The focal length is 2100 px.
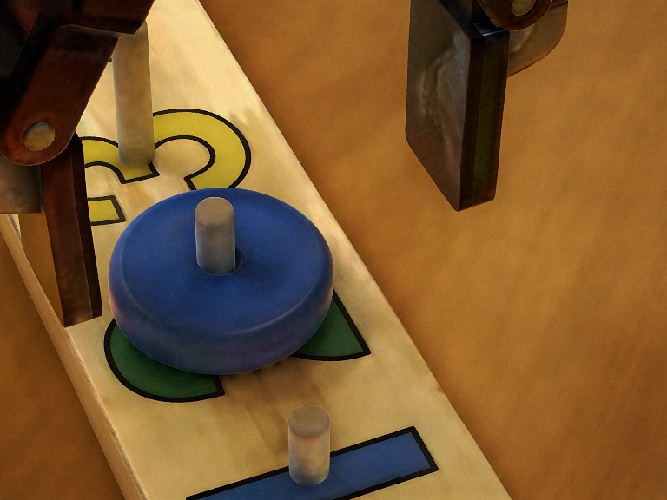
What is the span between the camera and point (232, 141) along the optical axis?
1.290ft

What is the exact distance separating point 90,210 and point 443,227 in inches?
2.62

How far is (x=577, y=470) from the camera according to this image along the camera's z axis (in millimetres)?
353

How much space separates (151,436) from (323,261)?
0.042 meters

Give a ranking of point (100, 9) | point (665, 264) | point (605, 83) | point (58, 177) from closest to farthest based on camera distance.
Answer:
point (100, 9)
point (58, 177)
point (665, 264)
point (605, 83)

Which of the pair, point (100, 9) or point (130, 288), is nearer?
point (100, 9)

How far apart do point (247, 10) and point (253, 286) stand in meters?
0.106

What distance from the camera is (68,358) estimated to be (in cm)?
36.1

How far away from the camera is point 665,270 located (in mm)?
388

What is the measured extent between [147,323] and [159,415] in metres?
0.015

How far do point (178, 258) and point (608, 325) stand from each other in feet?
0.261

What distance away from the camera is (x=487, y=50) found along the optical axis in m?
0.332

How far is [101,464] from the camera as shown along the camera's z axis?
1.156 ft

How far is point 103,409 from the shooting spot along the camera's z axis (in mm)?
345

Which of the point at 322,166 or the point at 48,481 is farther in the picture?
the point at 322,166

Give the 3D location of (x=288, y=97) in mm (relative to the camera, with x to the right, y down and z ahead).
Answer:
(-9, -31, 421)

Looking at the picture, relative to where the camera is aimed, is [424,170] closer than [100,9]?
No

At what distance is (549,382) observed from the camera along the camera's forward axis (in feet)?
1.205

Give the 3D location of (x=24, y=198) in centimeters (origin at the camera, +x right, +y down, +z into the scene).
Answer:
(-4.7, -0.8, 31.7)

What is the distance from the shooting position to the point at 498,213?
398 millimetres

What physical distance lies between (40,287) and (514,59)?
0.306ft

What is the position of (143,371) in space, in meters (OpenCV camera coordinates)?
(-0.032, 0.020, 0.351)

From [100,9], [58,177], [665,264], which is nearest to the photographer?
[100,9]
